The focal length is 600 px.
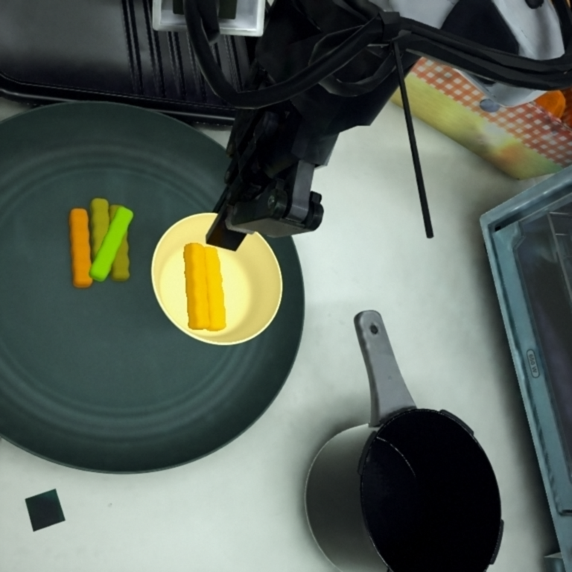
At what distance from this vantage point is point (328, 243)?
0.515 m

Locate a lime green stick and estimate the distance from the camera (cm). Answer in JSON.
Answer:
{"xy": [107, 243], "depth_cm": 39.3}

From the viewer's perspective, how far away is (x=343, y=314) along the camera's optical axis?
1.637 ft

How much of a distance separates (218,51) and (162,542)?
39.1 cm

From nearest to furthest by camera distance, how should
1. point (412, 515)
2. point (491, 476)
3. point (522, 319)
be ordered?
point (491, 476) < point (412, 515) < point (522, 319)

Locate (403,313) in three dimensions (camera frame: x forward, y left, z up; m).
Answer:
(0.528, -0.103, -0.024)

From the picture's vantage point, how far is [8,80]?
0.394 meters

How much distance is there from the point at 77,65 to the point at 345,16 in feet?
0.925

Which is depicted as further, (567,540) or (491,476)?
(567,540)

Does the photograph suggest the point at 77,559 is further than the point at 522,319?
No

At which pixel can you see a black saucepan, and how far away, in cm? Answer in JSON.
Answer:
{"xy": [377, 483], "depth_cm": 46.2}

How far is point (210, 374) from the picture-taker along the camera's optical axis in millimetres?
421

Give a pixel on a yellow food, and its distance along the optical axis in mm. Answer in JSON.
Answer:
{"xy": [194, 302], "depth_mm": 368}

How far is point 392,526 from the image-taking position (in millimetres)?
453

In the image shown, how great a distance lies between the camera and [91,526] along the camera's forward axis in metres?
0.366

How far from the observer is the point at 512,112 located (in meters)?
0.557

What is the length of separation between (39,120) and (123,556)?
283 mm

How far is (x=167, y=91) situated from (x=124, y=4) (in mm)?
81

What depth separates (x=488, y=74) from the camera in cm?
16.8

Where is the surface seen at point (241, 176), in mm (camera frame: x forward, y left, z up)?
(328, 24, 59)
